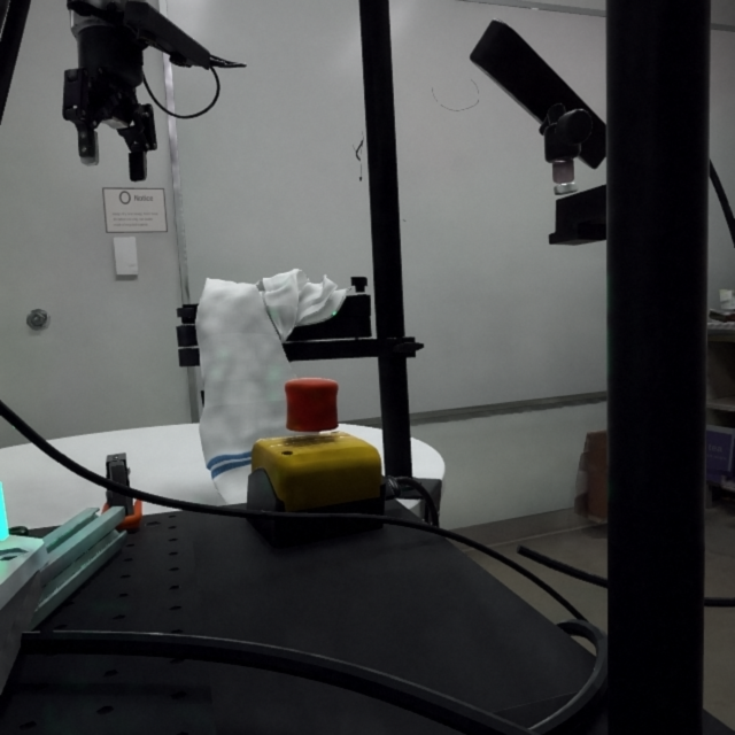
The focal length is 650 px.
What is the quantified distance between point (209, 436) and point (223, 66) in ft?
1.565

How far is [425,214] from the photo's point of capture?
2.352m

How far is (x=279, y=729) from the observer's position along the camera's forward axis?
240mm

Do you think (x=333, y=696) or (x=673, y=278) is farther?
(x=333, y=696)

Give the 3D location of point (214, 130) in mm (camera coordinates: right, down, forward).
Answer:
(-490, -757, 2090)

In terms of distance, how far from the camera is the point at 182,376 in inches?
83.30

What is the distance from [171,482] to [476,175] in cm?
185.6

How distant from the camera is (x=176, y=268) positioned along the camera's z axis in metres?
2.089

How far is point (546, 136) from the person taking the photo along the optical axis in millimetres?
516

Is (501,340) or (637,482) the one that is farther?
(501,340)

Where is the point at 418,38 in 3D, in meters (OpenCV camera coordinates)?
(0.180, -1.158, 2.303)

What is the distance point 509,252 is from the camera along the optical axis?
247.6cm

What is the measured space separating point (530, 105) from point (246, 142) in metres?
1.769

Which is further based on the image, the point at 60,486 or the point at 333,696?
the point at 60,486

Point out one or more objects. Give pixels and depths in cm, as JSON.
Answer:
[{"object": "black stand", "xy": [370, 26], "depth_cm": 75.5}]

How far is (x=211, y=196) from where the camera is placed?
6.890 feet

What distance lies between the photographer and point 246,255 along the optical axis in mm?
2148

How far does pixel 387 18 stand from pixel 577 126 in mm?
373
